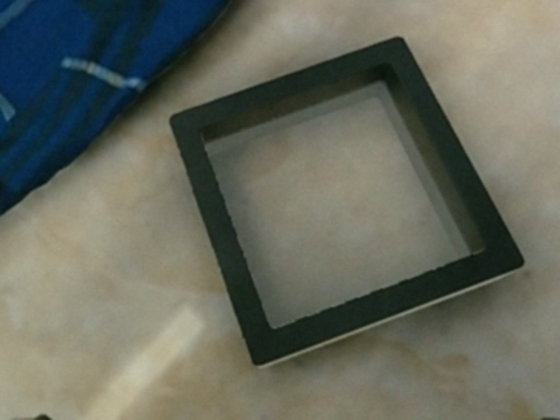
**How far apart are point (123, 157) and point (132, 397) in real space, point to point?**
2.7 inches

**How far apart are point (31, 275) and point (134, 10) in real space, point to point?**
3.3 inches

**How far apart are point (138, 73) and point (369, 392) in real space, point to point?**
4.3 inches

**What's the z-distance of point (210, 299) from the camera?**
6.3 inches

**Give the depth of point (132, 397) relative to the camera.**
6.0 inches

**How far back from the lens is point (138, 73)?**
6.3 inches

